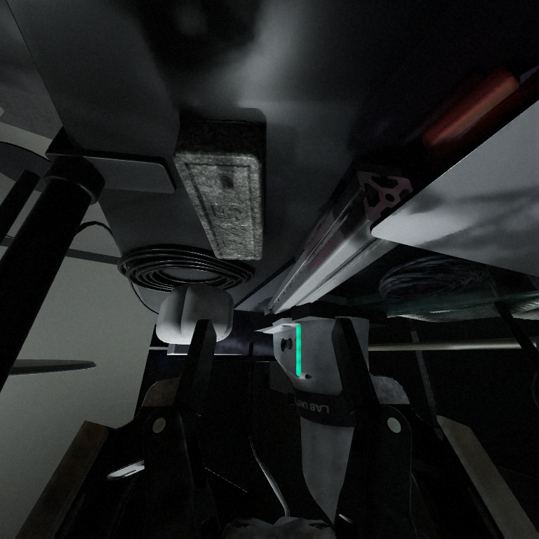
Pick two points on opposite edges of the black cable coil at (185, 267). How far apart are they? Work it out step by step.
Physical size ≈ 19.5 cm
Edges: (119, 270), (248, 266)
Size in pixels = √((248 − 119)² + (270 − 266)²) = 129 px
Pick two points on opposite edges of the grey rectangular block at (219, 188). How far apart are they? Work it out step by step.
Physical size ≈ 5.0 cm
Edges: (185, 188), (263, 188)
Size in pixels = 263 − 185 = 78 px
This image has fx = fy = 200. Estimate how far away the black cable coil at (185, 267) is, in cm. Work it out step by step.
Distance = focal length × physical size / size in pixels = 200 × 19.5 / 129 = 30.2 cm
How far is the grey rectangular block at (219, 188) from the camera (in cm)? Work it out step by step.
Distance = focal length × physical size / size in pixels = 200 × 5.0 / 78 = 12.8 cm
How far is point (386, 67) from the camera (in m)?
0.09
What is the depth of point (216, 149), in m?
0.11
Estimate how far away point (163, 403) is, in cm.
7.7
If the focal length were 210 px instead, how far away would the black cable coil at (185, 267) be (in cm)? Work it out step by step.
Distance = focal length × physical size / size in pixels = 210 × 19.5 / 129 = 31.7 cm
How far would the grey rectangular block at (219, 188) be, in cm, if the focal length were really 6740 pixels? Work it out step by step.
Distance = focal length × physical size / size in pixels = 6740 × 5.0 / 78 = 432.1 cm
